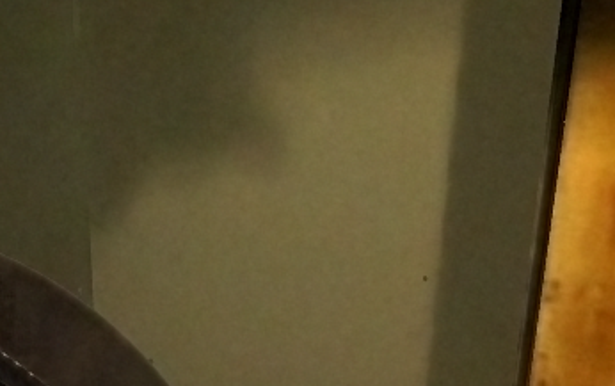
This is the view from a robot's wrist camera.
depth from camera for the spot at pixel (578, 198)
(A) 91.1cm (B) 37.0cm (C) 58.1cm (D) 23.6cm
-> D
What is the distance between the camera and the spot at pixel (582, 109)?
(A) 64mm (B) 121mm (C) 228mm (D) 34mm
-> C
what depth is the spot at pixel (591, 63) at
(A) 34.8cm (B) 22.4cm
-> B
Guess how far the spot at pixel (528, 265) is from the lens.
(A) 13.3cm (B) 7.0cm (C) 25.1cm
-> C
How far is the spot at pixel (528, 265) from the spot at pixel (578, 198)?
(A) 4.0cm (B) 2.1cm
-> B
